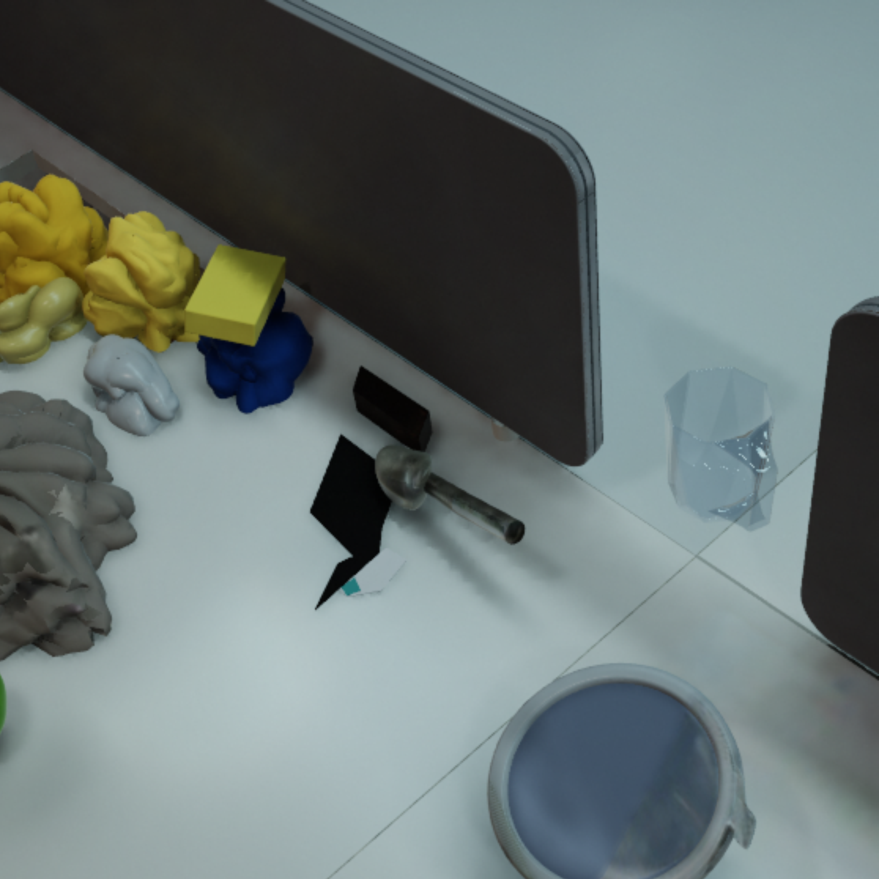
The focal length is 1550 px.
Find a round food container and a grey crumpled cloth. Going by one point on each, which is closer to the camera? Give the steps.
Round food container: at (567, 782), depth ≈ 99.7 cm
Grey crumpled cloth: at (38, 558), depth ≈ 122.7 cm
Compare the depths: 99.7 < 122.7
Answer: round food container
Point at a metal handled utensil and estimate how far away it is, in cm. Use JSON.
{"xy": [397, 479], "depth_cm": 124.6}
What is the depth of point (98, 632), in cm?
123.9
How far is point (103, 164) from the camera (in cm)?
166.9
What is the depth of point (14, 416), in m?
1.33
